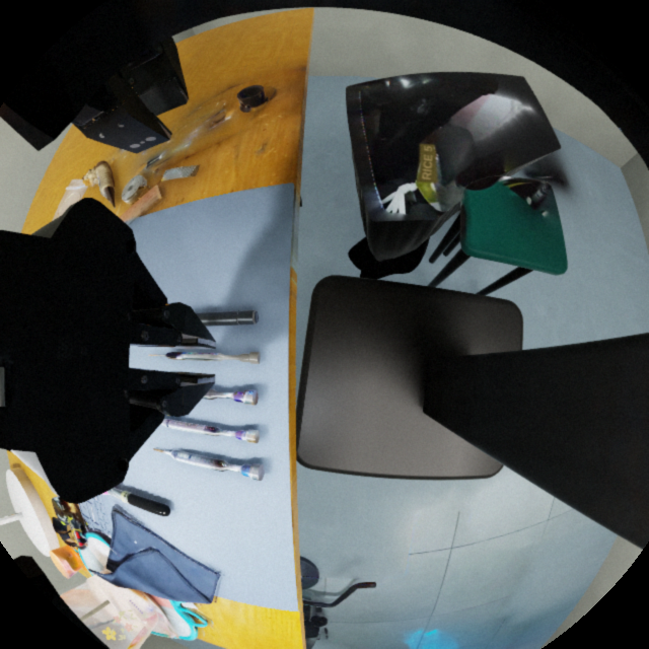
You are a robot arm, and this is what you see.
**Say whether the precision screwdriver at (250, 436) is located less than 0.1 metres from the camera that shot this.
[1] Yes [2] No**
2

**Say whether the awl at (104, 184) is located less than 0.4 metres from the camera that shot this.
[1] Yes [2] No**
1

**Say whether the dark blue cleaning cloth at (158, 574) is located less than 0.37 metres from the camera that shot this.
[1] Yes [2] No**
1

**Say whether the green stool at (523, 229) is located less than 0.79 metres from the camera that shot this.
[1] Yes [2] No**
1

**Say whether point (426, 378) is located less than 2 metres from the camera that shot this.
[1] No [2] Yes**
2

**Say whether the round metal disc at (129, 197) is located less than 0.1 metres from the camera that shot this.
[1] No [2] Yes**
1

